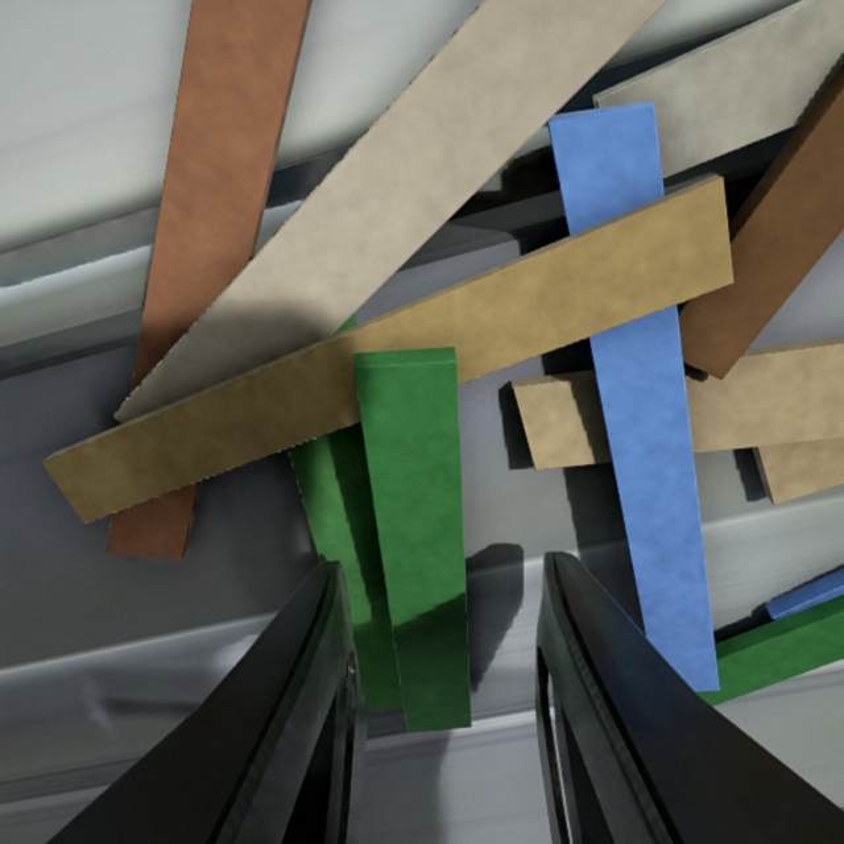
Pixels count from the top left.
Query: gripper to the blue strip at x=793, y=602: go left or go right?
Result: right
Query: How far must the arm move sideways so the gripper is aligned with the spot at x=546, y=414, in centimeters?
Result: right: 1.4 centimetres
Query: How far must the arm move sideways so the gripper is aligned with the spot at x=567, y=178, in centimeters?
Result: right: 1.2 centimetres
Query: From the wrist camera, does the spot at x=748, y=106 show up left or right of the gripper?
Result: right
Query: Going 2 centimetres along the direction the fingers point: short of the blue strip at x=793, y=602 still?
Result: no
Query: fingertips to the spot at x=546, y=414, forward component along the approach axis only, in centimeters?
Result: 0.8 centimetres
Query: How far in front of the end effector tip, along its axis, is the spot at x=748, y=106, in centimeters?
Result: 0.8 centimetres
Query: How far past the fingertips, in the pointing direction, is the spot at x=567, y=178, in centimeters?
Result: 0.5 centimetres
